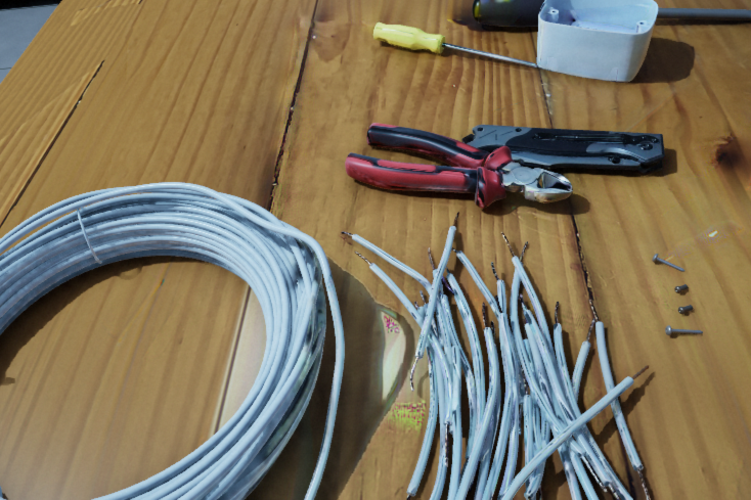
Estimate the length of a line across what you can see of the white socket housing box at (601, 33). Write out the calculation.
True span ~ 8.4 cm
Edges: (538, 23), (649, 42)
Span in the image = sqrt((649 - 538)**2 + (42 - 23)**2) = 113 px
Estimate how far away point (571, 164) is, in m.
0.49
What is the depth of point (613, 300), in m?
0.41
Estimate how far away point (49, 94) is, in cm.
67.5
